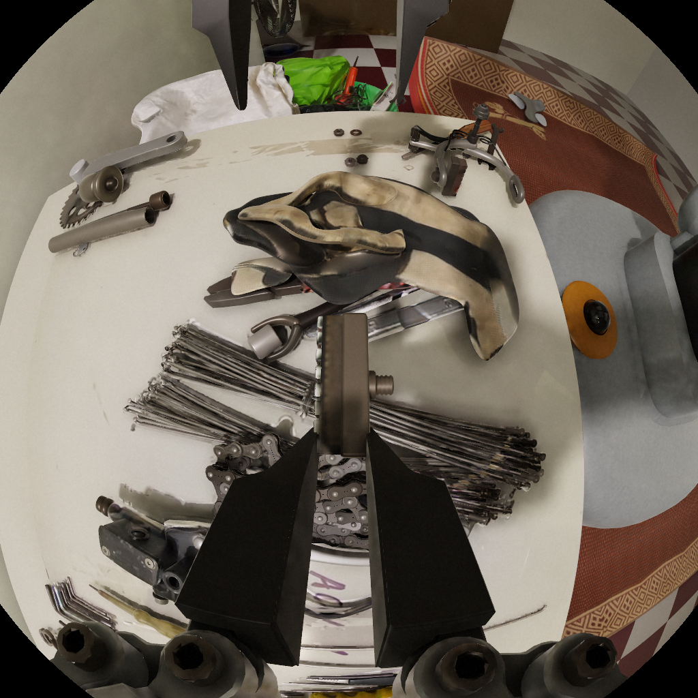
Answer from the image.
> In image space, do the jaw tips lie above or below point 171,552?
In the camera image, the jaw tips are above point 171,552.
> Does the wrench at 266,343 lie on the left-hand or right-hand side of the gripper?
left
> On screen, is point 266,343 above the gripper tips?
Yes.
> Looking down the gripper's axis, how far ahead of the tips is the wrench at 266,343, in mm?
Looks like 114 mm.
